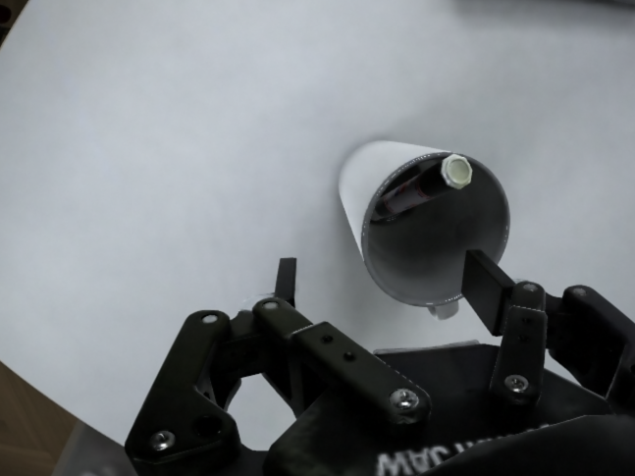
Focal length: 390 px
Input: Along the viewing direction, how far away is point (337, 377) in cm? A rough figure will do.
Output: 8
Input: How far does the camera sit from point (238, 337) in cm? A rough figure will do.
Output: 11
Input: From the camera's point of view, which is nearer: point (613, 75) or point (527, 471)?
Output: point (527, 471)
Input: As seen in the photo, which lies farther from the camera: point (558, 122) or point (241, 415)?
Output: point (241, 415)
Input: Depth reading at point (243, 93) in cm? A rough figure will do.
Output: 28
